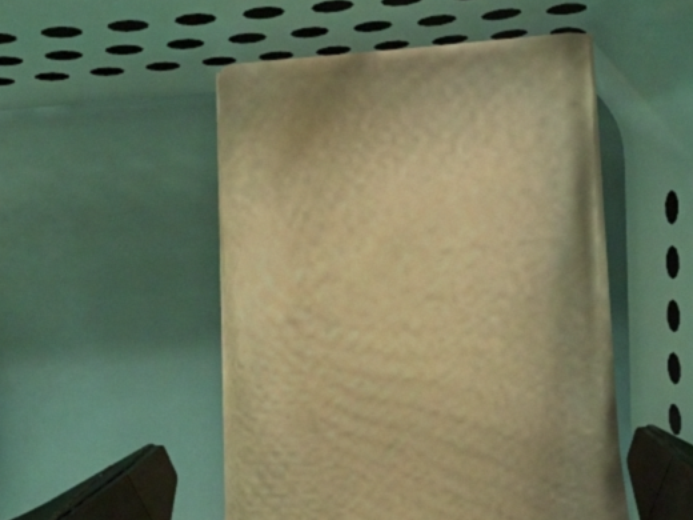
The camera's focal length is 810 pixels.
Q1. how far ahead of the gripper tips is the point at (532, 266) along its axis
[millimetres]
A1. 8 mm

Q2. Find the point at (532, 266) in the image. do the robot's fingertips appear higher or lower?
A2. lower

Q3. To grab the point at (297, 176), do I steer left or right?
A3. left

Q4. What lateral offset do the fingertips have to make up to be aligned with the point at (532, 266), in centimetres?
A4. 2 cm to the right

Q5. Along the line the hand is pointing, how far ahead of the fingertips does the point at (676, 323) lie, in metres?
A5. 0.03 m

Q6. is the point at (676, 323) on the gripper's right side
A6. yes

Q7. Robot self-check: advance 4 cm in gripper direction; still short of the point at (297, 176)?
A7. no

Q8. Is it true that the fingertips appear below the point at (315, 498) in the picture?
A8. no

